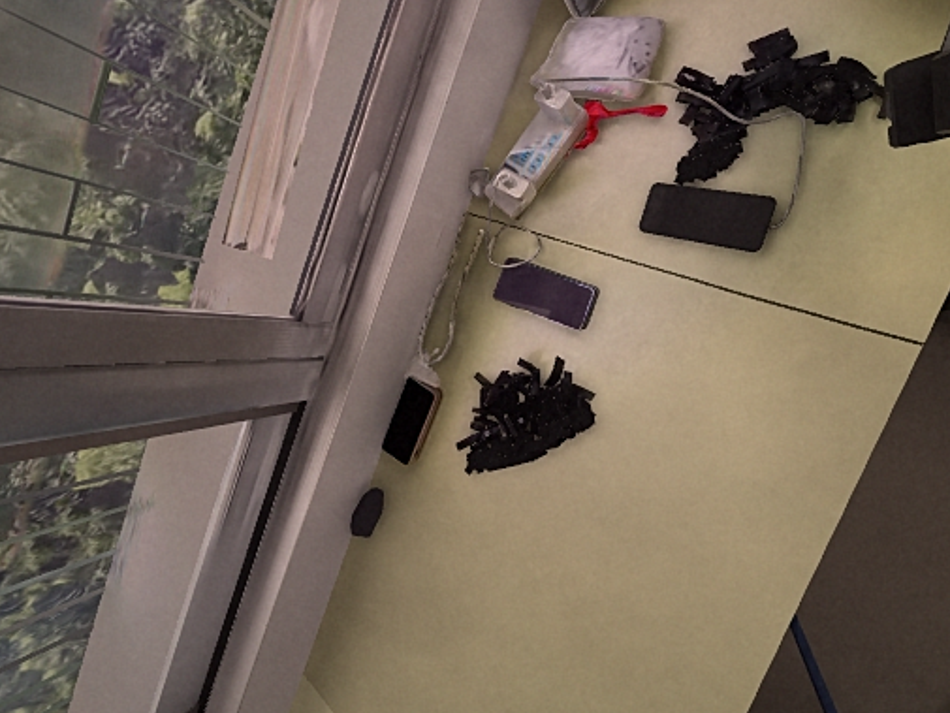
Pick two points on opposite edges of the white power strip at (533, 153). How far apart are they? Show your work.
Real size ~ 8.2 cm
Opposite edges: (517, 141), (556, 170)
Size in pixels = sqrt((556 - 517)**2 + (170 - 141)**2) = 49 px
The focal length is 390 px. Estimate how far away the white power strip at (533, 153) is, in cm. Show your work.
Distance = focal length * real size / size in pixels = 390 * 8.2 / 49 = 65.3 cm
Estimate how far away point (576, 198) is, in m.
0.62
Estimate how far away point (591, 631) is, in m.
0.55
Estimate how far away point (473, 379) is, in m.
0.68
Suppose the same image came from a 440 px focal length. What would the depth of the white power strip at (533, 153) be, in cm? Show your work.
Distance = focal length * real size / size in pixels = 440 * 8.2 / 49 = 73.6 cm
